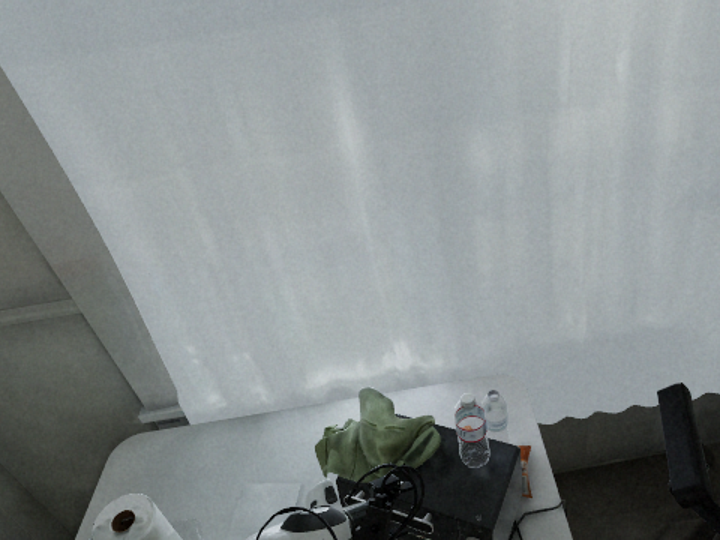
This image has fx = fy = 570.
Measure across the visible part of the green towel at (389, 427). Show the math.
Physical span: about 28.2 cm
Opposite edges: (315, 444), (433, 417)
Span in pixels = sqrt((433 - 315)^2 + (444 - 417)^2) = 121 px
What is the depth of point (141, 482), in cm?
152.3
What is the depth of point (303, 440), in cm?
156.6
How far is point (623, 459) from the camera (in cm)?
221.4
